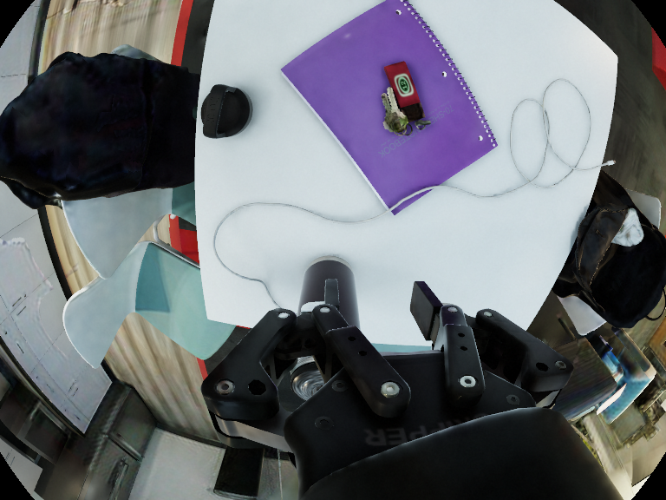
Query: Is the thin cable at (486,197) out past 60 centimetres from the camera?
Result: no
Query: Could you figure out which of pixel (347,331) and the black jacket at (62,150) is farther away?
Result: The black jacket at (62,150), it's more distant.
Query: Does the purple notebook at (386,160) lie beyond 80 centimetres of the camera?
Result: no
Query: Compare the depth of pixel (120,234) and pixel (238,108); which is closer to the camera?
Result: Pixel (238,108) is nearer.
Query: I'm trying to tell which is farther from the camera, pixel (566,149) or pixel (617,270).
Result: Pixel (617,270) is further away.
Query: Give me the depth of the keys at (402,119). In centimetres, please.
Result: It's about 31.6 centimetres away.
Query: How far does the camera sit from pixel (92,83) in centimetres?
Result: 21.5 centimetres, roughly.
